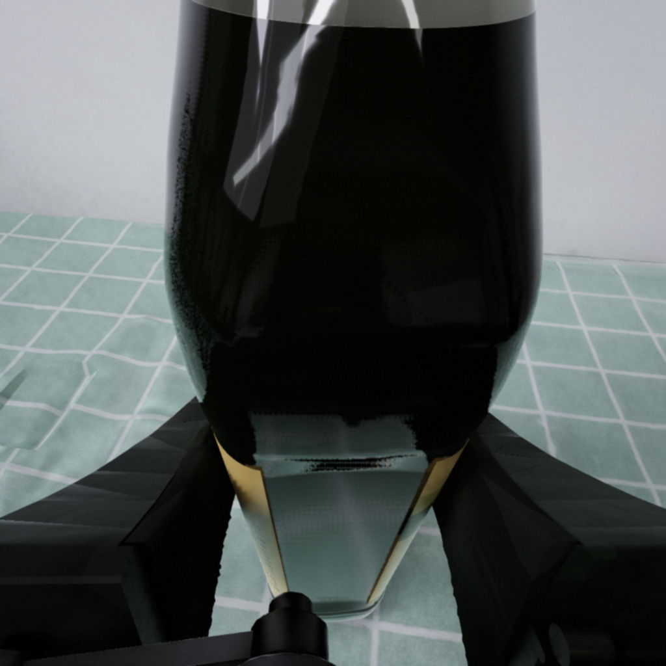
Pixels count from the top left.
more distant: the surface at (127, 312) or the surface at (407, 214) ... The surface at (127, 312)
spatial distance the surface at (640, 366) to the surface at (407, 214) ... 0.31 meters
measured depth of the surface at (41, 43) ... 0.28 meters
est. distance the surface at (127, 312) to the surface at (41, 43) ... 0.19 meters
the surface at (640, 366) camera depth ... 0.27 meters
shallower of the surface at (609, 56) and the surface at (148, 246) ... The surface at (609, 56)
